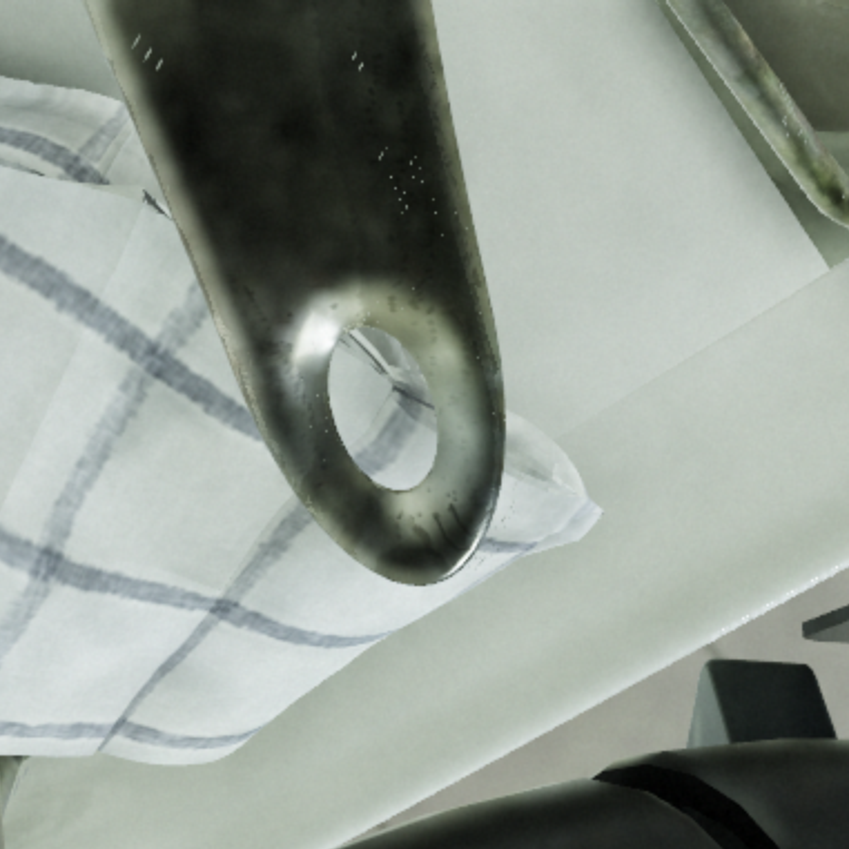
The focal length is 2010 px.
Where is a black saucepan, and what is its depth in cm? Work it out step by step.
Location: (377, 215)
Edges: (209, 312), (469, 206)
Span in pixels = sqrt((469 - 209)^2 + (312 - 206)^2) = 281 px
Real span: about 2.3 cm
Distance = focal length * real span / span in pixels = 2010 * 2.3 / 281 = 16.5 cm
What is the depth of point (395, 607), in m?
0.339
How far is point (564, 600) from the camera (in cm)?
38.1
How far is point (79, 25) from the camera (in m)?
0.318
